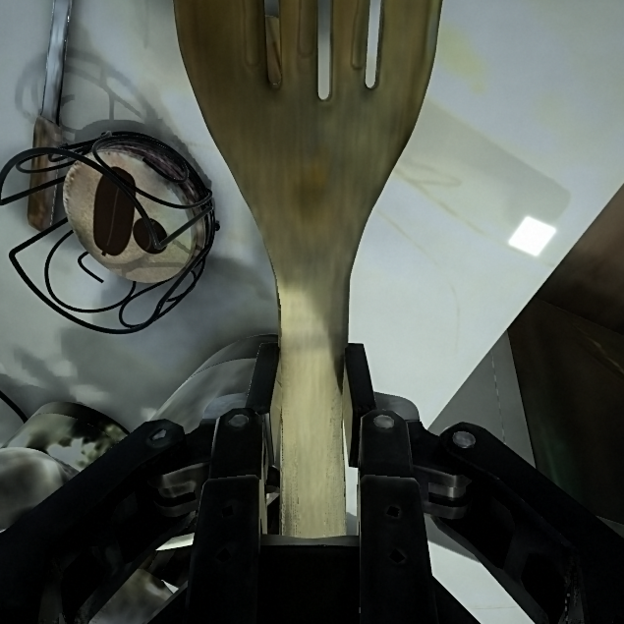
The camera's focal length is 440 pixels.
Of the wooden utensils at <304, 147> and the wire holder at <145, 138>, the one in front from the camera's view is the wooden utensils.
The camera's distance to the metal skimmer at <52, 93> comes out to 29.9 cm.
Relative to the camera, point <51, 83> sits at a depth of 29.5 cm.
For point <130, 116> versus point <461, 45>, closer to the camera is point <461, 45>.
Point <540, 305> is at a depth of 112.1 cm.
Depth-wise, point <398, 409> exceeds point <282, 553> by 4.1 cm.
From where the picture was taken, point <340, 132> is about 11.4 cm away.
